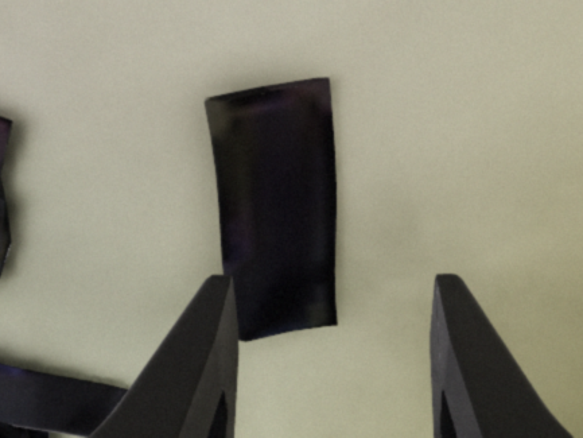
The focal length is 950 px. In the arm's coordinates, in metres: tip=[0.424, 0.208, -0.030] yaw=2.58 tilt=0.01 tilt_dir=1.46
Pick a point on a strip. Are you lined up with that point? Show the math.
Strip: pixel (296, 196)
Going straight down, the gripper lands at: (334, 253)
Gap right in the image ≈ -0.005 m
Gap up in the image ≈ 0.012 m
Image right, in the arm's axes = (cos(yaw), sin(yaw)) = (cos(2.58), sin(2.58)) = (-0.846, 0.533)
Image up, in the arm's axes = (-sin(yaw), cos(yaw)) = (-0.533, -0.846)
Move = gap right × image right + gap up × image up = -0.005 × (-0.846, 0.533) + 0.012 × (-0.533, -0.846) = (-0.002, -0.013) m
New position = tip + move = (0.424, 0.208) + (-0.002, -0.013) = (0.422, 0.195) m
Distance to move = √((-0.002)² + (-0.013)²) = 0.013 m
Lined up (within 0.02 m)? 0.013 < 0.02, so yes
